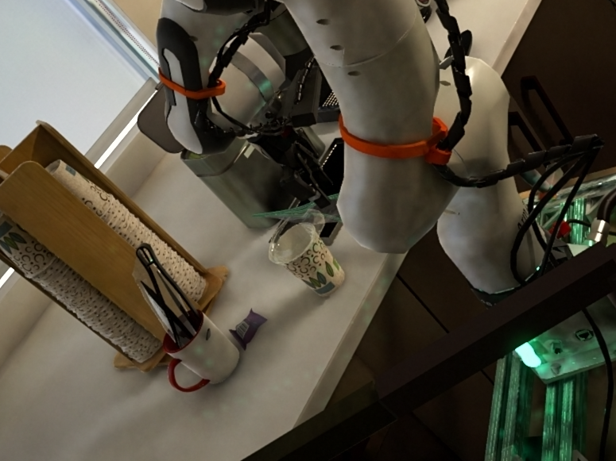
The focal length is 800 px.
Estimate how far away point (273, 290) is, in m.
1.496
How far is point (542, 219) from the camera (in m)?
1.228
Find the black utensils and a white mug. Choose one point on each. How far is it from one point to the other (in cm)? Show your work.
Black utensils: at (188, 302), depth ≈ 135.9 cm
White mug: at (201, 354), depth ≈ 134.8 cm
Offset across the image ≈ 8.8 cm
Depth offset = 135.9 - 134.8 = 1.1 cm
Total distance = √(offset across the image² + depth offset²) = √(8.8² + 1.1²) = 8.9 cm
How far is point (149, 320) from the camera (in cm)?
147.8
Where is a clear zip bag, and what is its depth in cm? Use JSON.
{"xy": [296, 242], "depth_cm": 140.1}
